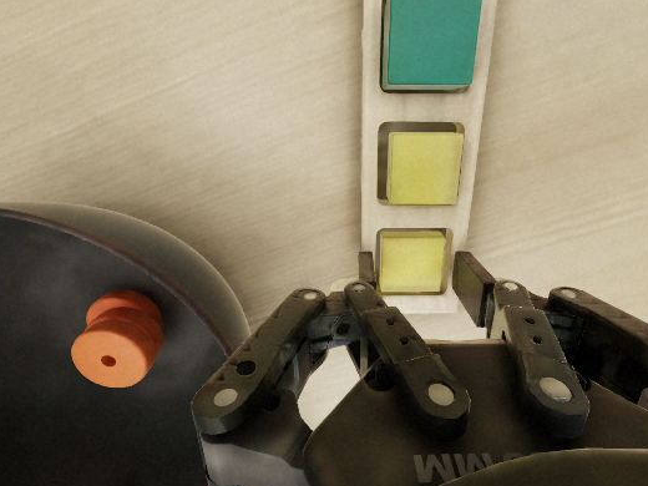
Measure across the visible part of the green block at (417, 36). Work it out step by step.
Actual size ≈ 3.6 cm
Endpoints: (383, 36), (477, 38)
Apparent size = √((477 − 383)² + (38 − 36)²) = 94 px
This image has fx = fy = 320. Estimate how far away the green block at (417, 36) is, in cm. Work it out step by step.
Distance from the camera = focal length × actual size ÷ apparent size = 320 × 3.6 ÷ 94 = 12.3 cm
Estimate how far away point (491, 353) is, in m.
0.091
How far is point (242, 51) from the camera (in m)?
0.146
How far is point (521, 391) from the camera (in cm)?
7.5
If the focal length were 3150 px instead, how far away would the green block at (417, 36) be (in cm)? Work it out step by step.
Distance from the camera = focal length × actual size ÷ apparent size = 3150 × 3.6 ÷ 94 = 120.6 cm
